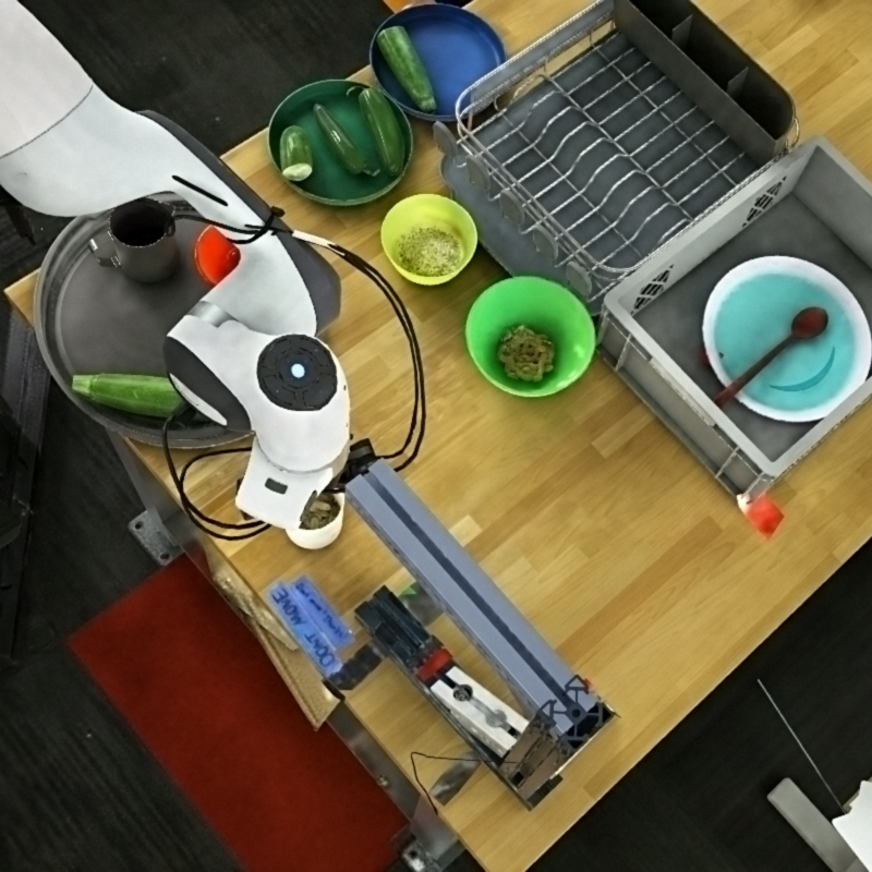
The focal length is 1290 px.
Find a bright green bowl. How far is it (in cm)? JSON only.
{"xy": [523, 299], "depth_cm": 160.9}
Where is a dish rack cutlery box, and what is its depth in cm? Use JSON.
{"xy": [682, 44], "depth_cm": 171.4}
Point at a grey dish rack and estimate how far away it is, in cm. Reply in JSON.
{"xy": [570, 34], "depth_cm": 170.4}
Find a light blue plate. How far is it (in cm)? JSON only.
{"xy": [742, 309], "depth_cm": 166.7}
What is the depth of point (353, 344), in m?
1.587
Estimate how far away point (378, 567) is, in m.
1.490
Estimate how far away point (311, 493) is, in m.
1.222
